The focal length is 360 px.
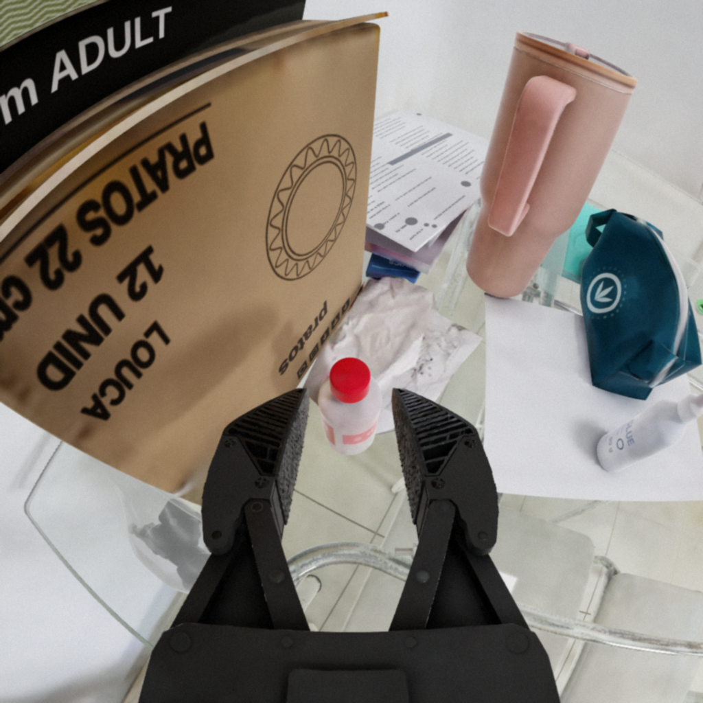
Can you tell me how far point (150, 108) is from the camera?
0.074 m

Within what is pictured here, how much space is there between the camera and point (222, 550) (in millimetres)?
87

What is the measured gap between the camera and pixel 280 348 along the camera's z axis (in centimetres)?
24.5

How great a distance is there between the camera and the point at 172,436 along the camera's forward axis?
0.168 meters

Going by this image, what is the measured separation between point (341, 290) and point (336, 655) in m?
0.278

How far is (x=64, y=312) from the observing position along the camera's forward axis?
3.37 inches

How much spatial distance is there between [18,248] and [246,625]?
0.115m

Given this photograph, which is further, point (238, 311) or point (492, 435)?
point (492, 435)

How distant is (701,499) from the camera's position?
238mm

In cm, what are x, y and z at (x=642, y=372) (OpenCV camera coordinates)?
(26.8, 1.9, 25.6)

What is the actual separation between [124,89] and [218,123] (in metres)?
0.042

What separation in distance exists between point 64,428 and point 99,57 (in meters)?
0.134

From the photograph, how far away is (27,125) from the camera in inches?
2.54

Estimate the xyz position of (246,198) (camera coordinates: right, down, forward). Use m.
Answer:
(-0.045, -0.065, 0.139)

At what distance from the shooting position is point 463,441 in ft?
0.416

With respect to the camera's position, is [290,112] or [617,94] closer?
[290,112]

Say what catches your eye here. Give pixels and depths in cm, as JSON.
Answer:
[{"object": "pink tumbler", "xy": [561, 139], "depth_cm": 19.8}, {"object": "white squeeze bottle", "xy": [663, 422], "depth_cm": 19.6}, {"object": "teal zip pouch", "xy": [618, 303], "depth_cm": 29.9}]

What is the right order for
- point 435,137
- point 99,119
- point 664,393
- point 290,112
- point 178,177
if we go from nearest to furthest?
point 99,119
point 178,177
point 290,112
point 664,393
point 435,137
